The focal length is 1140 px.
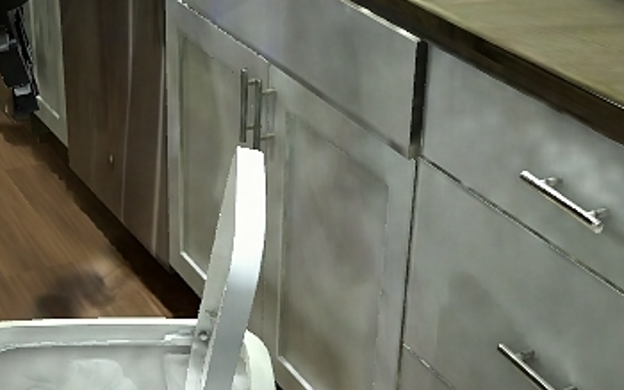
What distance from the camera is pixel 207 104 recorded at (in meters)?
2.084

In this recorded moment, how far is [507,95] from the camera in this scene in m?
1.303

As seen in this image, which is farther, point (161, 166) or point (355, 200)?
point (161, 166)

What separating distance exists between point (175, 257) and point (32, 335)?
989 mm

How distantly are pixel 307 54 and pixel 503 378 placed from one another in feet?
1.871

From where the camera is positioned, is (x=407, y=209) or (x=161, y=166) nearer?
(x=407, y=209)

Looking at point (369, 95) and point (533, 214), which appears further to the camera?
point (369, 95)

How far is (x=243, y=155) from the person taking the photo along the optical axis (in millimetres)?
1203

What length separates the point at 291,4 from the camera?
1700 millimetres

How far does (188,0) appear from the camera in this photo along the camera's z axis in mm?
2051

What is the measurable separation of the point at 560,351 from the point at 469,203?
0.718ft

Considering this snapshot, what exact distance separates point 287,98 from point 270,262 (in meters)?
0.318

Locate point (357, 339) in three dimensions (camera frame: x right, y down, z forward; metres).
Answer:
(0.070, 0.221, 1.753)

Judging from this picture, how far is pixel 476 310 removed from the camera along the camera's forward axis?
143.6 cm

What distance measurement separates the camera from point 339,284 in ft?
5.806

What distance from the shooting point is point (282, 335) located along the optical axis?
78.32 inches

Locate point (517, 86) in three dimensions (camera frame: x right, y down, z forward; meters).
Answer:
(0.230, -0.122, 1.264)
